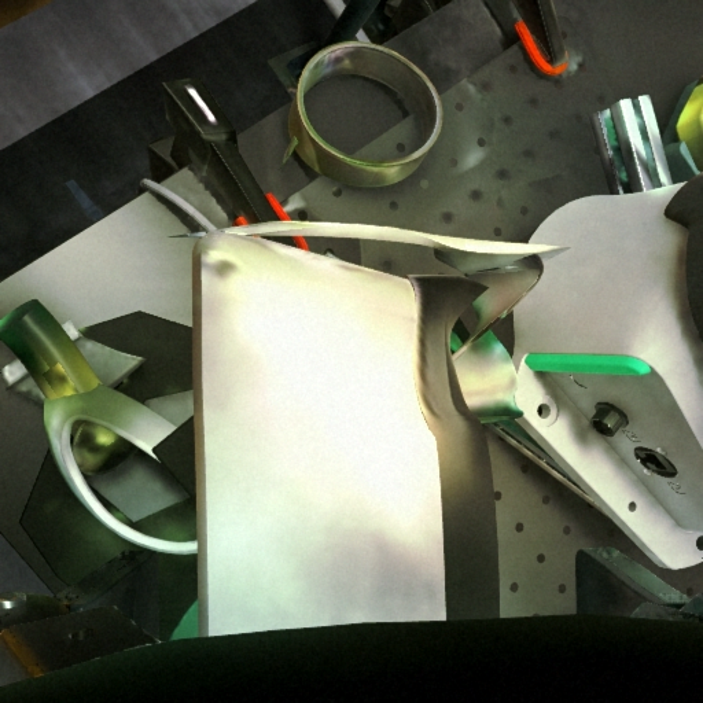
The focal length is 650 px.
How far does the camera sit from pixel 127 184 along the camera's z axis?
3.773ft

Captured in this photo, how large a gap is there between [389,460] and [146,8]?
127.8 centimetres

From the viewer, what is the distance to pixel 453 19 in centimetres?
41.7

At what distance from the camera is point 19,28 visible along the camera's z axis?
3.617 ft

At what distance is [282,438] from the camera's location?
0.431 ft

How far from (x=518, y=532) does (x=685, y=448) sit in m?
0.123

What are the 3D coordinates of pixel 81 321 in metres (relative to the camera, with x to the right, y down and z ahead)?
(-0.136, -0.015, 0.327)

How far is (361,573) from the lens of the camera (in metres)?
0.139

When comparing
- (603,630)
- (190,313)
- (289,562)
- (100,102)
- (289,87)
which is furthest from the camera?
(289,87)

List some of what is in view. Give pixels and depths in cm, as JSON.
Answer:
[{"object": "curved white shell", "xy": [289, 466], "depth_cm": 13.1}]

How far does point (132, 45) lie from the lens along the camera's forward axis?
1.168m

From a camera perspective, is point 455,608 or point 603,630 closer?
point 603,630

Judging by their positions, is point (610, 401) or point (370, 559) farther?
point (610, 401)

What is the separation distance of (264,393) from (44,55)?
1221 millimetres

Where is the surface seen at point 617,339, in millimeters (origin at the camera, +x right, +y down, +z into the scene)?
(120, -5, 292)

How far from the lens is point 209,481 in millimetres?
125

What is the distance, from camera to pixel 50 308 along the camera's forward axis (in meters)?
0.322

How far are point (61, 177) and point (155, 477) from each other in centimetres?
94.5
